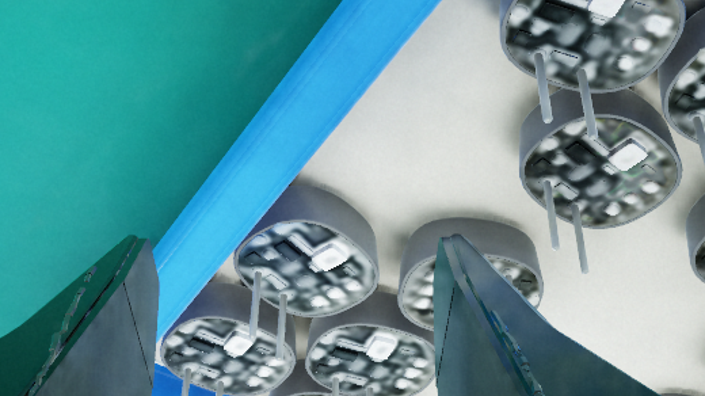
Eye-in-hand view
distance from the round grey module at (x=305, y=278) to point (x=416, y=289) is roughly 2 centimeters
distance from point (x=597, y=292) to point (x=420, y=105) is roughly 6 centimeters
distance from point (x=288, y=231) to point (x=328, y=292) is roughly 2 centimeters
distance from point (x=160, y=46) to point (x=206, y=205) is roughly 3 centimeters
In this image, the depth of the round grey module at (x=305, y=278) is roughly 23 centimeters.
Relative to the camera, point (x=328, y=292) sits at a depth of 23 centimeters.
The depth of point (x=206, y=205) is 20 centimeters.
